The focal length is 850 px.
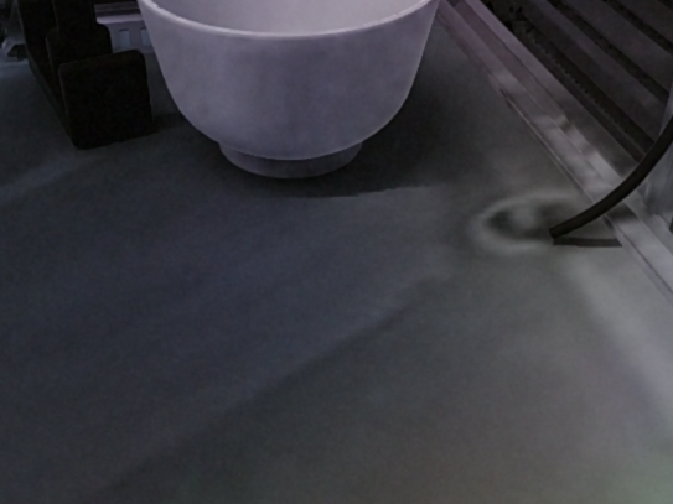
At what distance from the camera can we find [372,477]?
0.224 meters

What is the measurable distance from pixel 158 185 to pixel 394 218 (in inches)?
3.70

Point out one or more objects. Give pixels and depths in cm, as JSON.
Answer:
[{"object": "holder", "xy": [58, 57], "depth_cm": 35.8}, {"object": "cable", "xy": [596, 209], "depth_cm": 29.2}]

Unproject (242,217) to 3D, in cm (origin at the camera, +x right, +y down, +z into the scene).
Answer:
(-3.5, -1.3, 31.4)

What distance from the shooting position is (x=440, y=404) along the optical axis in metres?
0.245

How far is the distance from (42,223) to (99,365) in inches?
3.18

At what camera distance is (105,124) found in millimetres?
347

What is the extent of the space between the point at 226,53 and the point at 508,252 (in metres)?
0.119

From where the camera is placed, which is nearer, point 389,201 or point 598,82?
point 389,201

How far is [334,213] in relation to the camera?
0.317 meters

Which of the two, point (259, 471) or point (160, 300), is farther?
point (160, 300)

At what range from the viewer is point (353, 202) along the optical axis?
0.323 meters

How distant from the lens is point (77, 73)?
32.9 centimetres

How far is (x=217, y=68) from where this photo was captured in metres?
0.283

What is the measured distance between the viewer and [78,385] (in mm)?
246

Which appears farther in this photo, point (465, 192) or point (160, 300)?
point (465, 192)

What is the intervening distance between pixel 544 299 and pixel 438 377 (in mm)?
52

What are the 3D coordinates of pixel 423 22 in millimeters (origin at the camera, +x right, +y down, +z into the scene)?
(30, -80, 295)
